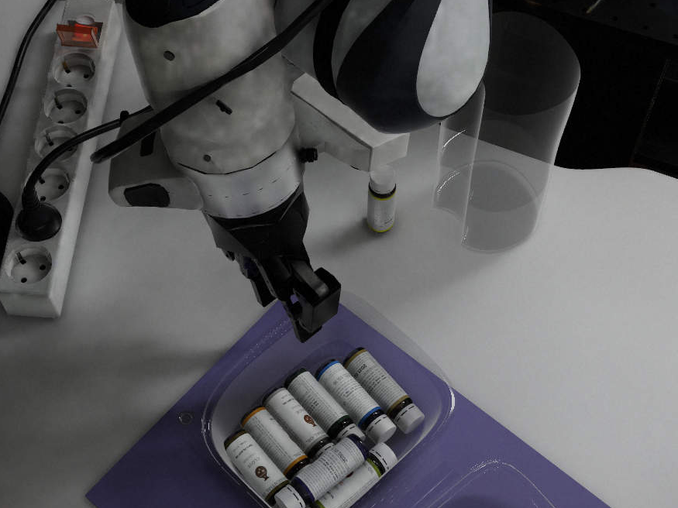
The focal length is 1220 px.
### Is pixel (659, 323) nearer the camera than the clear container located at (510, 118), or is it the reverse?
The clear container located at (510, 118) is closest.

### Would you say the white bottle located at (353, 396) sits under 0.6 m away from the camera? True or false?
False

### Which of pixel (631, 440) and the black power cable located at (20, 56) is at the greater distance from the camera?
The black power cable located at (20, 56) is further away.

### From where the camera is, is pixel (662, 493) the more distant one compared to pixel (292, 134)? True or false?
True

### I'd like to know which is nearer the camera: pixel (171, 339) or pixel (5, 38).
Pixel (171, 339), I think.

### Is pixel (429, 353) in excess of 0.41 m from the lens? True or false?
True

